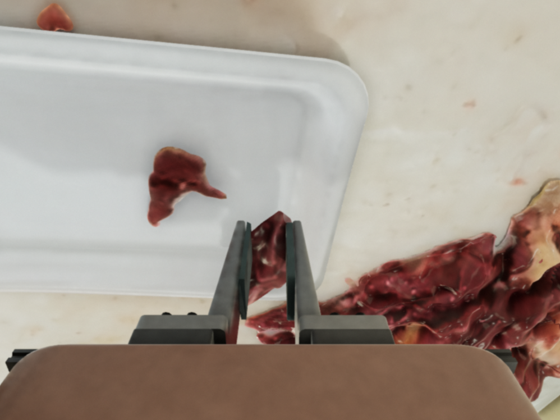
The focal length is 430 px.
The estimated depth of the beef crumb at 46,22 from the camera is 165 mm.
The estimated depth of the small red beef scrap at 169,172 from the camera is 203 mm.
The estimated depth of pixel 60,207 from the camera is 225 mm.
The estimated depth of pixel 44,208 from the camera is 224 mm.
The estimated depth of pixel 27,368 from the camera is 111 mm.
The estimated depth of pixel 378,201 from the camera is 242 mm.
